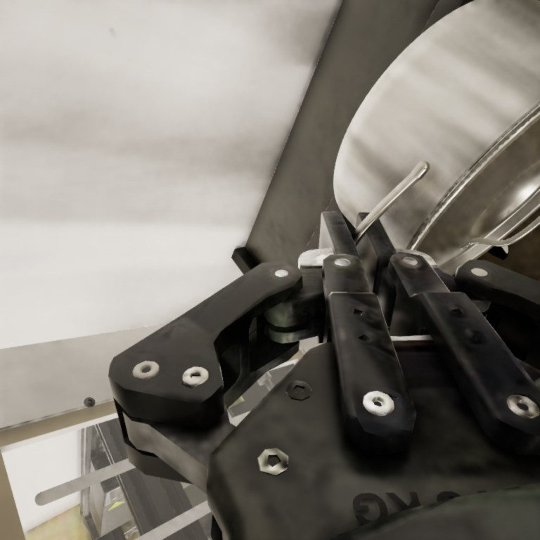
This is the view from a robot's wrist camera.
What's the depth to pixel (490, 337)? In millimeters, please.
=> about 90mm
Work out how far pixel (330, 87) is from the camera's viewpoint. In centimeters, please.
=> about 28.7cm
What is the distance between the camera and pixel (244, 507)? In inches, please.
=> about 2.6in
